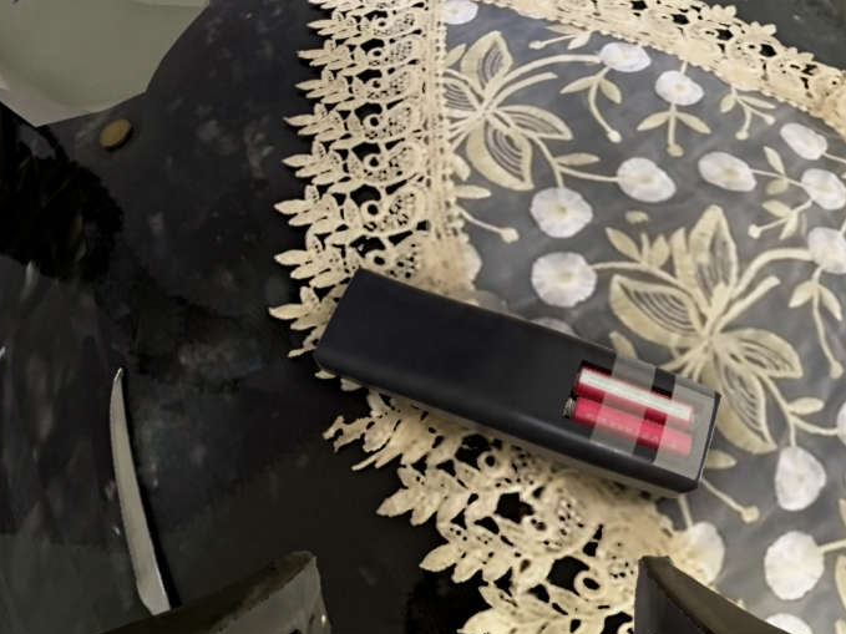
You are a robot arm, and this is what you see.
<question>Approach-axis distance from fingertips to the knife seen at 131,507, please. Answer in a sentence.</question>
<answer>It's 9.8 centimeters.</answer>
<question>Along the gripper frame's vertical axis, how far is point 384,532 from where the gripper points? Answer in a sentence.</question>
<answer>Move 6.0 centimeters down.</answer>
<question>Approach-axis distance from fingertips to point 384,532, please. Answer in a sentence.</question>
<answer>It's 10.3 centimeters.</answer>
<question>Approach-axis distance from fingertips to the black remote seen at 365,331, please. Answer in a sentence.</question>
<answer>It's 13.2 centimeters.</answer>
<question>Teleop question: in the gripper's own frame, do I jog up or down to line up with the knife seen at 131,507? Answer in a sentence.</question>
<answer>Move the gripper down.</answer>
